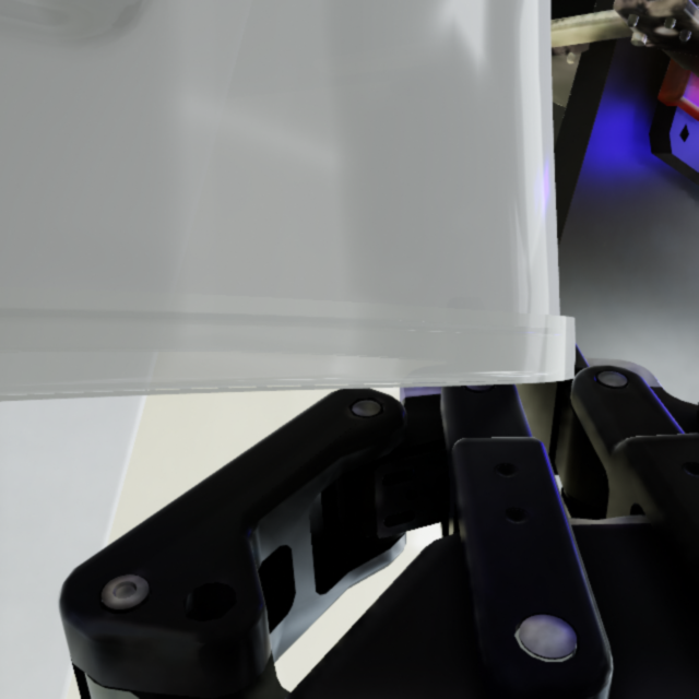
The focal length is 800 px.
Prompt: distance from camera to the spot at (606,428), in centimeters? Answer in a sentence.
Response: The camera sees the spot at (606,428) at a depth of 11.4 cm.

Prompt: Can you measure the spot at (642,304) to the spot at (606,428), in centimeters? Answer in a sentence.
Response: The Euclidean distance from the spot at (642,304) to the spot at (606,428) measures 33.8 cm.

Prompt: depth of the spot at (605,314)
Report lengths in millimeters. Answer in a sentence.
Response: In camera coordinates, the spot at (605,314) has a depth of 410 mm.

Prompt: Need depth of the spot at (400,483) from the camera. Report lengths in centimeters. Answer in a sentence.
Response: The estimated depth of the spot at (400,483) from the camera is 12.2 cm.

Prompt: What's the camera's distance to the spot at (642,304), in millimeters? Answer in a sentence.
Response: In this image, the depth of the spot at (642,304) is roughly 429 mm.

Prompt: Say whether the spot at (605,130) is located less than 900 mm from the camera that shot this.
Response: yes

